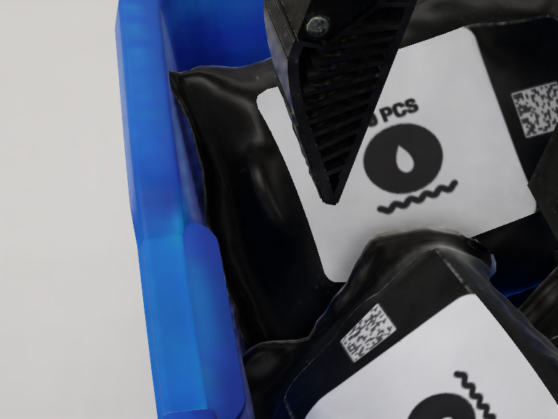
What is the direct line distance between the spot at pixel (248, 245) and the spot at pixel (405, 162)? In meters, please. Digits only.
0.048
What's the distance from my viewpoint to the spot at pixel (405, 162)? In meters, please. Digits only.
0.576
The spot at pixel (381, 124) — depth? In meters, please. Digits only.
0.575
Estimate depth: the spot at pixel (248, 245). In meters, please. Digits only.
0.565
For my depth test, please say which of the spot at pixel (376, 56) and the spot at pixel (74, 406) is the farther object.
spot at pixel (74, 406)
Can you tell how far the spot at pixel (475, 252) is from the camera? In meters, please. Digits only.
0.560
